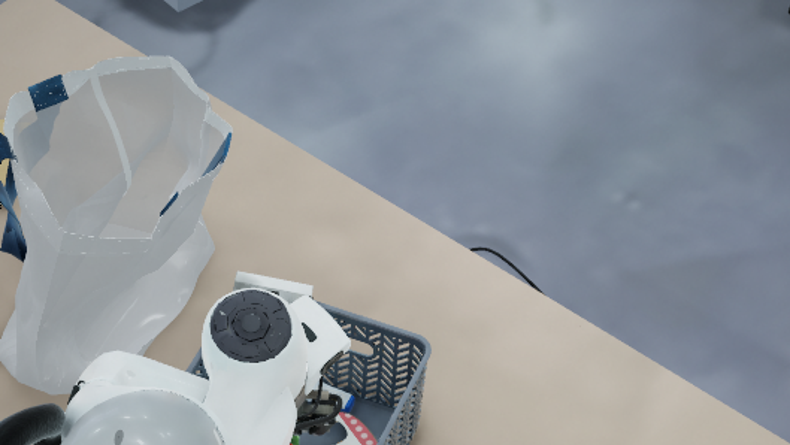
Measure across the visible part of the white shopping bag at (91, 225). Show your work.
Physical span ~ 23.3 cm
Opposite edges: (5, 225), (205, 225)
Span in the image = 205 - 5 = 200 px
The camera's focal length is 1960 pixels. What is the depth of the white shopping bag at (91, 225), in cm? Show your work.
Distance = focal length * physical span / span in the image = 1960 * 23.3 / 200 = 228.3 cm
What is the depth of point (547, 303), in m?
2.265
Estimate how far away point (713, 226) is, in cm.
364.7
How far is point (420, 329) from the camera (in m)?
2.218
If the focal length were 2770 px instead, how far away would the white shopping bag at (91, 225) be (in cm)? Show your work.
Distance = focal length * physical span / span in the image = 2770 * 23.3 / 200 = 322.7 cm
